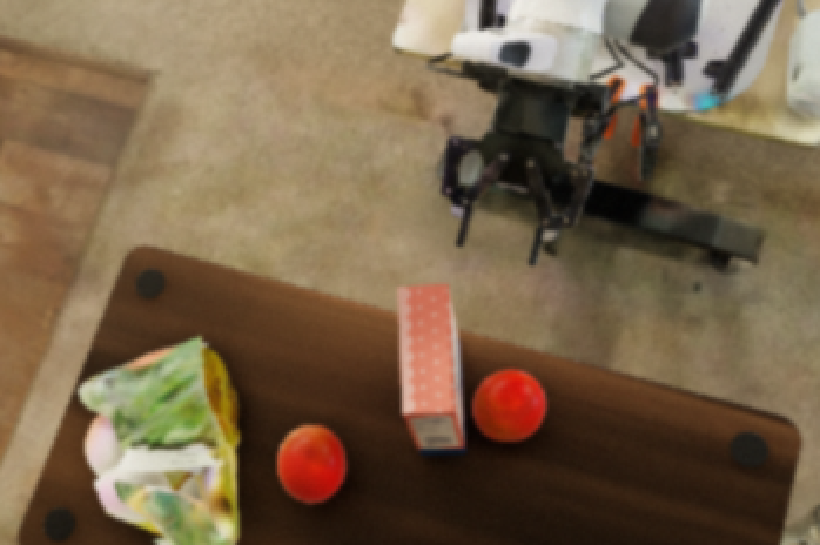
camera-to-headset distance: 1.73 meters
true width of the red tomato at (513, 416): 0.06 meters
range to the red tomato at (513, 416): 0.94 meters
